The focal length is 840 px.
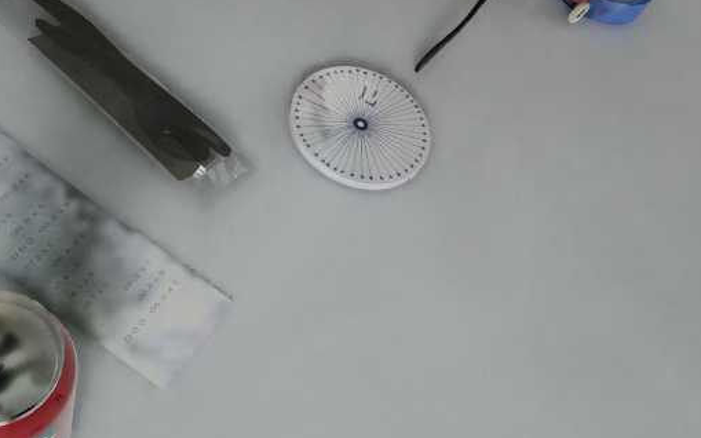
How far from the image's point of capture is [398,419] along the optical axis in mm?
494

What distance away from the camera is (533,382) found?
0.535m

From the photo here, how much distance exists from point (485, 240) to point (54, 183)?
285 millimetres

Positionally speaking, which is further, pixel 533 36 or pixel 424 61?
pixel 533 36

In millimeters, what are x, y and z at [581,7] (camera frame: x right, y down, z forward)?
(193, -177, 710)

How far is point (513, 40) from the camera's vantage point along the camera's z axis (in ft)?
2.285

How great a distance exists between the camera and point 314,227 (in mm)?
543

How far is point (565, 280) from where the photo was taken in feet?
1.917

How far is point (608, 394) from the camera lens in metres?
0.547

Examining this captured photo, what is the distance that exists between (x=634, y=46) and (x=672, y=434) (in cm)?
34.8

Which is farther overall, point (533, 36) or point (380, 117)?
point (533, 36)

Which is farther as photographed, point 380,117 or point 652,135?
point 652,135

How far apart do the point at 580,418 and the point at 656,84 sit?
0.325 meters

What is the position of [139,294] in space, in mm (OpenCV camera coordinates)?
(-121, 43, 480)

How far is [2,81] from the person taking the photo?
52.6 cm

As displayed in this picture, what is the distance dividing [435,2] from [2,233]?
1.297ft

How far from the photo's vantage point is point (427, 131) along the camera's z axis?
605 mm
